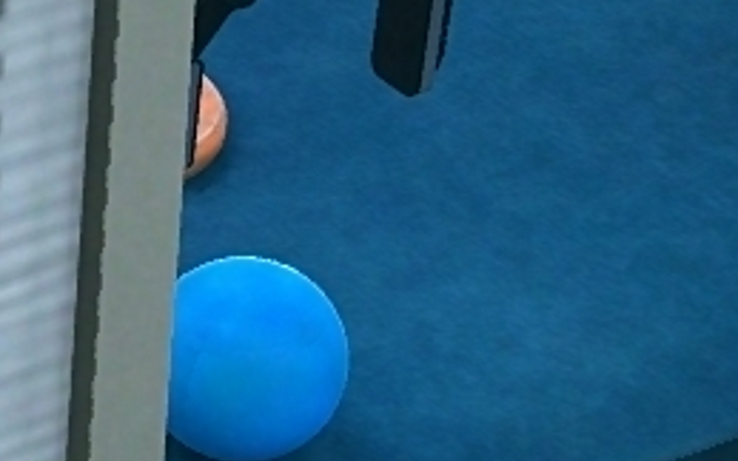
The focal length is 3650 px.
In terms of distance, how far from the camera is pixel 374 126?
131.2 cm

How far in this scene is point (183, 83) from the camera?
0.85 m

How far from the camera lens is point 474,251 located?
125.2 cm

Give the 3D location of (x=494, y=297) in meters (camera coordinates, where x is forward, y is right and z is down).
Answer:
(1.230, 0.042, 0.022)

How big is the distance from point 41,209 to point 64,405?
6.3 centimetres

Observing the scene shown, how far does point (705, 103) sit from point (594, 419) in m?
0.21

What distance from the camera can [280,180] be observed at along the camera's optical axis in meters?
1.27

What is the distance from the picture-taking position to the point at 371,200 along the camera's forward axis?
50.04 inches

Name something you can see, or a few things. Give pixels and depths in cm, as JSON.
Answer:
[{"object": "blue ball", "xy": [255, 402], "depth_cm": 110.2}]

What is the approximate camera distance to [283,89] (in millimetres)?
1326

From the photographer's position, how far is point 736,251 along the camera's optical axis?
50.02 inches

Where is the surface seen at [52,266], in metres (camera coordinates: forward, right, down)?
(0.871, -0.075, 0.009)

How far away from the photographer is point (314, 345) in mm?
1110
